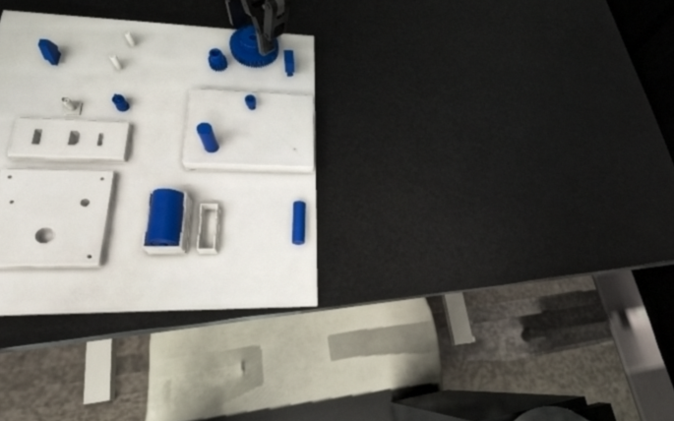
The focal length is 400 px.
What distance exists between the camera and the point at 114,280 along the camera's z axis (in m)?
0.445

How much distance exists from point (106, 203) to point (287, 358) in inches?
22.40

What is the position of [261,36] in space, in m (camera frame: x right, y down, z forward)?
(-0.088, -0.208, 0.528)

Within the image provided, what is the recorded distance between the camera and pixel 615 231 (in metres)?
0.513

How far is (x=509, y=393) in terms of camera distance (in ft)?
1.916

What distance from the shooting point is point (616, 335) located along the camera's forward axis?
1.237 meters

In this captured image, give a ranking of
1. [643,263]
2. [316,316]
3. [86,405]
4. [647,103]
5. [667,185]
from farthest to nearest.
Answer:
[86,405], [316,316], [647,103], [667,185], [643,263]

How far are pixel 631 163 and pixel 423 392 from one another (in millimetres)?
636

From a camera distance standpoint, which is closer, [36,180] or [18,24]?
[36,180]

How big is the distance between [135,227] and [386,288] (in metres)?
0.288

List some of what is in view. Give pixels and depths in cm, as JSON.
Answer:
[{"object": "blue thick cylinder", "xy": [169, 231], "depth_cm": 43.9}, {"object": "white task board", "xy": [31, 184], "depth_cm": 47.5}]

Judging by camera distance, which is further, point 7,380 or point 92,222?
point 7,380

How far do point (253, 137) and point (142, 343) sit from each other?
0.933m

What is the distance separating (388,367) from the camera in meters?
0.902

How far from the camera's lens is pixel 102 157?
493 millimetres

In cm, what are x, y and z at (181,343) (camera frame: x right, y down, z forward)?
(-33.8, 30.1, 90.6)

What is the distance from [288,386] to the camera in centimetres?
87.7

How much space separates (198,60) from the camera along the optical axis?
22.36 inches
